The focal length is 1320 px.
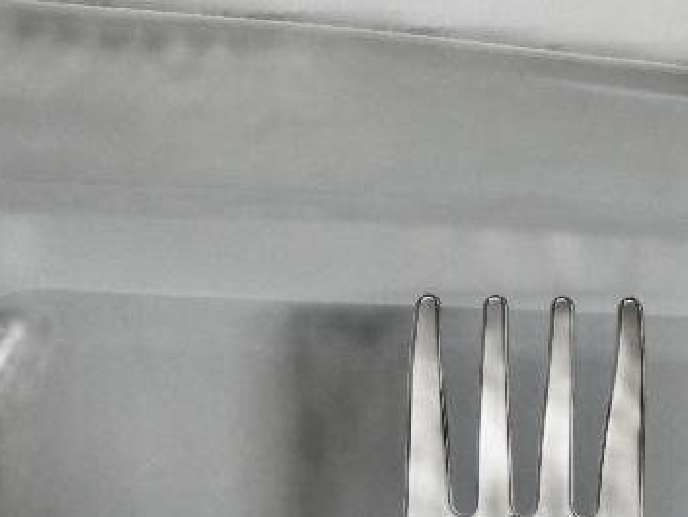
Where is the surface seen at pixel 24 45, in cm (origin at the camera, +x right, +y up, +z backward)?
(-2.0, 1.3, -8.4)

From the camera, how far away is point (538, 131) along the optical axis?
92 mm

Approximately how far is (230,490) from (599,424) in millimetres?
47

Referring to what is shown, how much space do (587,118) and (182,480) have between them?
0.078m

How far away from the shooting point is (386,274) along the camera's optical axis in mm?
125

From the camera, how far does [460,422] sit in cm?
16.2

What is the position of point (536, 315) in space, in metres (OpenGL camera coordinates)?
(0.024, -0.007, -0.161)

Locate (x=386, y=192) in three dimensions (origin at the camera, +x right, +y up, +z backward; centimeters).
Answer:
(0.3, 0.5, -9.0)

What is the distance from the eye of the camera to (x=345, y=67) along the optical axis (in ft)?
0.292

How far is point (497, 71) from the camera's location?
9.2 centimetres

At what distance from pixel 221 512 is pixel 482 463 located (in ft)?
0.105

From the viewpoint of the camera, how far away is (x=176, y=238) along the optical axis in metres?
0.102

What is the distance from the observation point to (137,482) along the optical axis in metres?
0.152

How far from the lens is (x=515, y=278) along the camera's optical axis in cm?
12.7

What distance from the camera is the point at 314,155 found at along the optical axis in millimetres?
88
